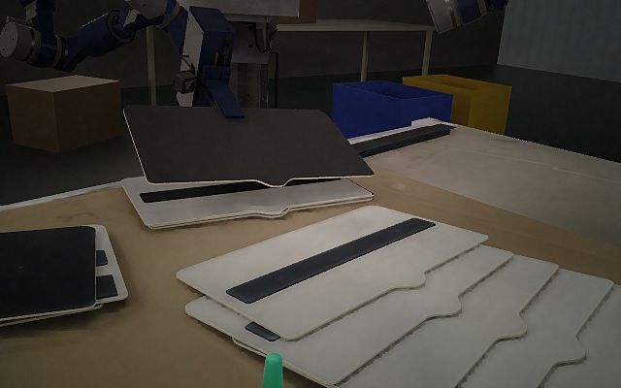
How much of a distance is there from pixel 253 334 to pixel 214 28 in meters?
0.481

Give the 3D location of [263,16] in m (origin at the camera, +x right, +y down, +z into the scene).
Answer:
(-0.096, -0.363, 1.160)

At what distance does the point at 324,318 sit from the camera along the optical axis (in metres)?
0.428

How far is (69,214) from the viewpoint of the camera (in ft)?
2.069

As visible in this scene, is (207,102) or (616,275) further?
(207,102)

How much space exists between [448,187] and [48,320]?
0.537m

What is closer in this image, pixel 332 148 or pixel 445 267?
pixel 445 267

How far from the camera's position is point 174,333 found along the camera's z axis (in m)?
0.427

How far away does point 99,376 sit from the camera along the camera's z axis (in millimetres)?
376

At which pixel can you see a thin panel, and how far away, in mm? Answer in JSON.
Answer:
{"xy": [178, 150], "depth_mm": 642}

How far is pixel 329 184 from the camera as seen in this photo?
2.435 ft

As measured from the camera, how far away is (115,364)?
38.9 centimetres

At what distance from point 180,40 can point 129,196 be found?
30.8 cm

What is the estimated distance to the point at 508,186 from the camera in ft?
2.637

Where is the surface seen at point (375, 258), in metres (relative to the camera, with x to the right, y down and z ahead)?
(0.062, 0.061, 0.536)

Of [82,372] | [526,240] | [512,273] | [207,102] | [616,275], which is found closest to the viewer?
[82,372]

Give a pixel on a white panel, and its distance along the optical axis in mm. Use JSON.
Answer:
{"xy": [537, 345], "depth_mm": 407}

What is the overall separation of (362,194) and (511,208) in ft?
0.628

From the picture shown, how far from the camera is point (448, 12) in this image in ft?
3.072
